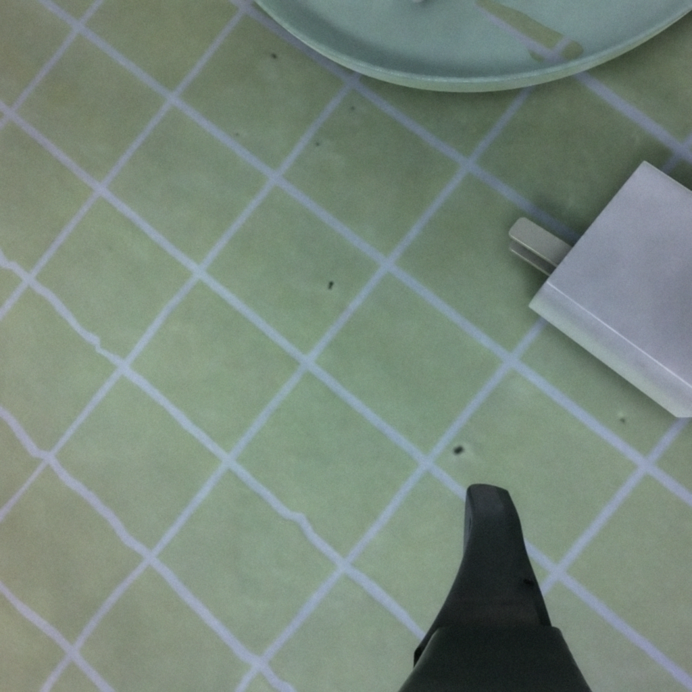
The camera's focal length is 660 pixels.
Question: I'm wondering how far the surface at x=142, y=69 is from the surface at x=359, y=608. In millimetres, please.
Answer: ~191 mm

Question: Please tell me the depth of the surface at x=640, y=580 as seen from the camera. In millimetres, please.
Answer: ~183 mm

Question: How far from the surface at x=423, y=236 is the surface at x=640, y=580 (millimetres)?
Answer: ~116 mm

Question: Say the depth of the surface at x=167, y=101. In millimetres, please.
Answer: ~225 mm

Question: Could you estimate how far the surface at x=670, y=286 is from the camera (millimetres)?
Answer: ~163 mm

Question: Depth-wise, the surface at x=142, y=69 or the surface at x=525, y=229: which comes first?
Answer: the surface at x=525, y=229

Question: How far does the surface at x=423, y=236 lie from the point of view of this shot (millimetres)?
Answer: ~204 mm

